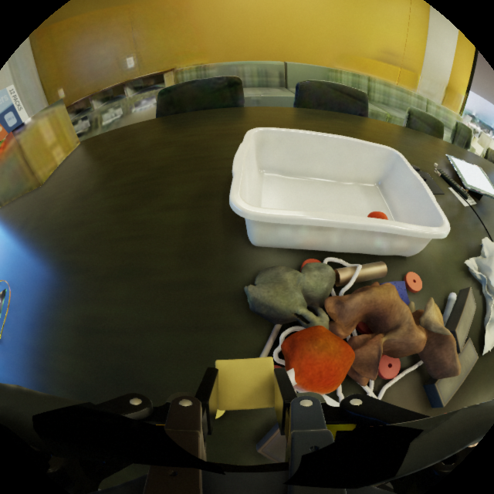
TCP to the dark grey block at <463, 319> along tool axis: 9.0 centimeters
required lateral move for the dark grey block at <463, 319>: right
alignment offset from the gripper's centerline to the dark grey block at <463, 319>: 34.6 centimeters to the right, then 2.5 centimeters down
